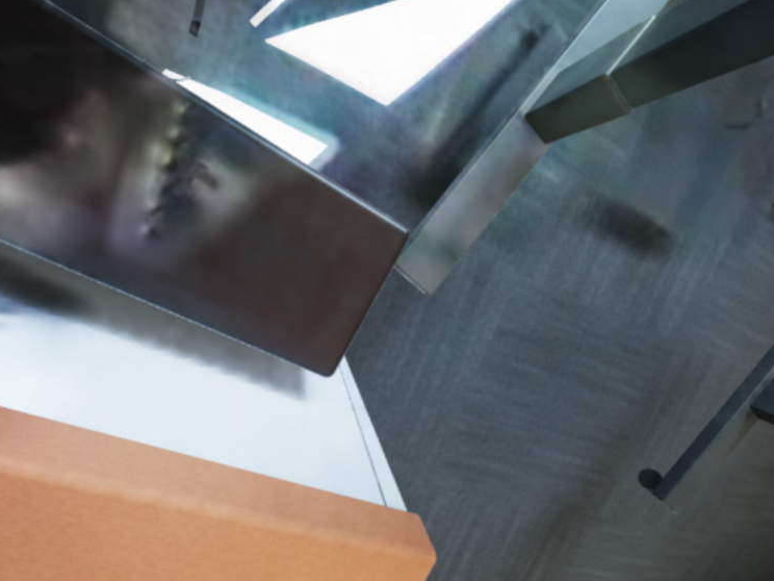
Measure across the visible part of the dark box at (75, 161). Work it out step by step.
True size ≈ 15.7 cm
Edges: (20, 249), (140, 59)
Apparent size = √((140 - 20)² + (249 - 59)²) = 225 px
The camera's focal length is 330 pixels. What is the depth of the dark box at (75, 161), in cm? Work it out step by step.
Depth = focal length · true size / apparent size = 330 · 15.7 / 225 = 23.0 cm
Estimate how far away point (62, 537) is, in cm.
14.5
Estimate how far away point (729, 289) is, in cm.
99.2
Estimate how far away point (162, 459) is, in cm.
17.3
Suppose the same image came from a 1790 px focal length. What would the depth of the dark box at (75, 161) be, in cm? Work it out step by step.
Depth = focal length · true size / apparent size = 1790 · 15.7 / 225 = 124.9 cm
